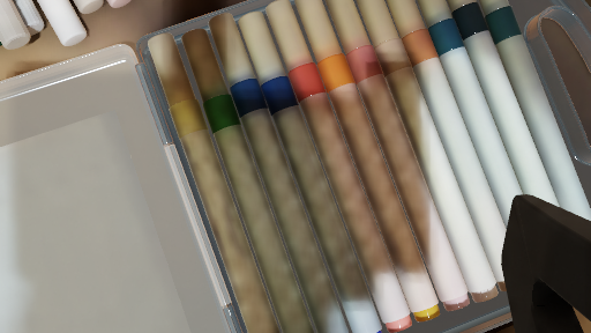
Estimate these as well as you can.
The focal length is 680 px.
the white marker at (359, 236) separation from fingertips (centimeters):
13
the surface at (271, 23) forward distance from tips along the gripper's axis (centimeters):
15
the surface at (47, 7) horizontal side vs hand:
left
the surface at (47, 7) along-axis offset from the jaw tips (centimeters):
14
